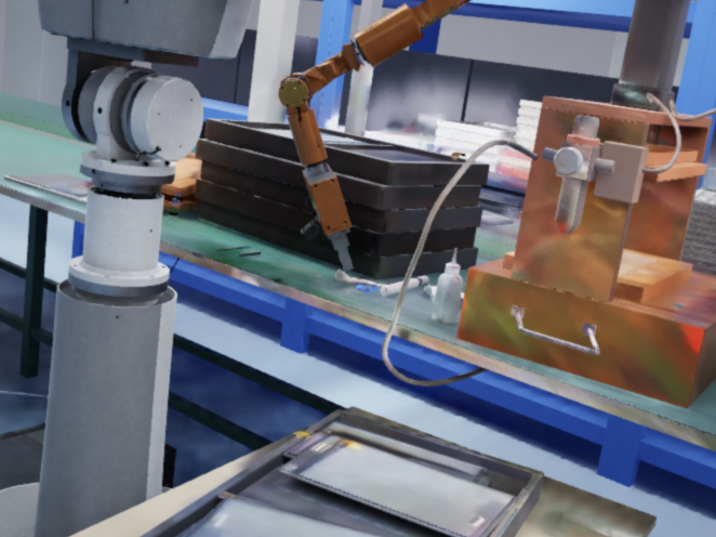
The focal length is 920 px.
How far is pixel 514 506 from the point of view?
3.777ft

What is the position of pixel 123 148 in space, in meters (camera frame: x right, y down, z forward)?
(-0.307, -0.157, 1.210)

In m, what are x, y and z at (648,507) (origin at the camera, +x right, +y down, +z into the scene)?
(0.825, 0.678, 2.607)

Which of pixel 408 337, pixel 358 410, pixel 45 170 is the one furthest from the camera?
pixel 45 170

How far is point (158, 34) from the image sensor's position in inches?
43.03

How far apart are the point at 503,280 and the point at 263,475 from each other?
41.3cm

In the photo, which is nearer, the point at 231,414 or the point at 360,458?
the point at 360,458

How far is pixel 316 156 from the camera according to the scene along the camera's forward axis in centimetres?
145.1

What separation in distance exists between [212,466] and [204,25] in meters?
1.609

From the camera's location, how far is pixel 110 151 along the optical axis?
1194 mm

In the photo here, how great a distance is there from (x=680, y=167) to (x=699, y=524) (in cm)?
160.2

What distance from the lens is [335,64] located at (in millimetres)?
1454

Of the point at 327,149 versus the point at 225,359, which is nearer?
the point at 327,149

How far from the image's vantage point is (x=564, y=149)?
1.115m

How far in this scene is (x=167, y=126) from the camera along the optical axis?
1178mm

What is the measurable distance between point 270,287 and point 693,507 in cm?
173.4

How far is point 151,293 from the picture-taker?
4.080ft
